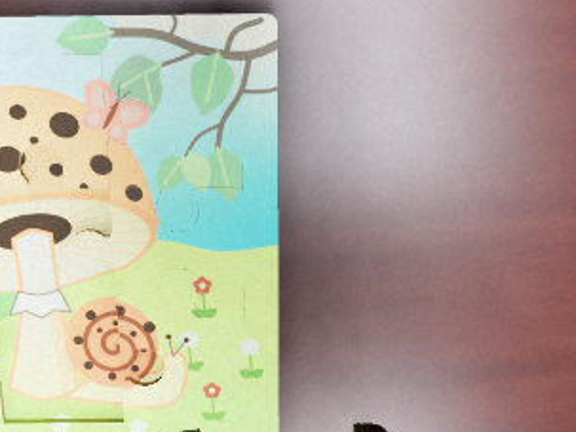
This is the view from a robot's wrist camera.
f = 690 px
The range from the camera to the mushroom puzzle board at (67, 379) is 0.23 m.
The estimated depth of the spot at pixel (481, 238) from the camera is 0.23 m.
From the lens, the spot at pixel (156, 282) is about 0.22 m away.
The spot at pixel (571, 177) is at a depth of 0.22 m.
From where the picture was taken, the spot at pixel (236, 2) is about 0.20 m away.
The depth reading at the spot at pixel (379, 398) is 0.24 m.
